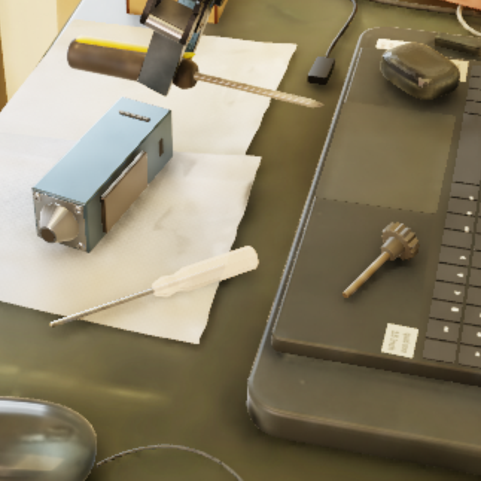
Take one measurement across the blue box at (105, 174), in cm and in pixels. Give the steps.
True size ≈ 5.8 cm
Endpoints: (73, 146), (135, 200)
Apparent size = √((135 − 73)² + (200 − 146)²) = 82 px
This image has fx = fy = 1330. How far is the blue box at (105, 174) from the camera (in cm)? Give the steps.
Depth = focal length × true size / apparent size = 1330 × 5.8 / 82 = 94.1 cm
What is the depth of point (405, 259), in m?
0.842
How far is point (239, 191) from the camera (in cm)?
94.5
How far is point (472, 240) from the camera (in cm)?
85.8
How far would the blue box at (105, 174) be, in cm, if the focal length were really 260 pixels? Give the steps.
Depth = focal length × true size / apparent size = 260 × 5.8 / 82 = 18.4 cm
